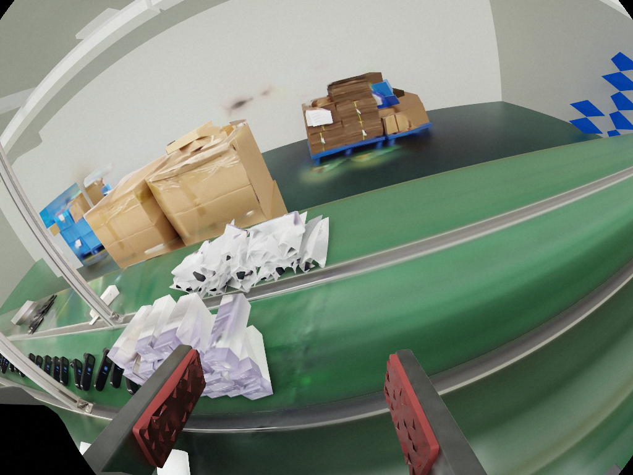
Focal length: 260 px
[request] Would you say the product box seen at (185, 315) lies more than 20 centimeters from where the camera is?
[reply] Yes.
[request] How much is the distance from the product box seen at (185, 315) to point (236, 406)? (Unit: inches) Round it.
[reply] I'd say 9 inches.
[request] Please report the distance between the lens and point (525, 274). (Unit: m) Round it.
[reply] 0.50 meters from the camera.
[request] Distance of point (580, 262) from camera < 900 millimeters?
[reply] Yes.
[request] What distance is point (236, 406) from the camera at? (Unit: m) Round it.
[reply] Its depth is about 0.45 meters.
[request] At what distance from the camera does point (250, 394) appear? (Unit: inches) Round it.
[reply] About 17 inches.
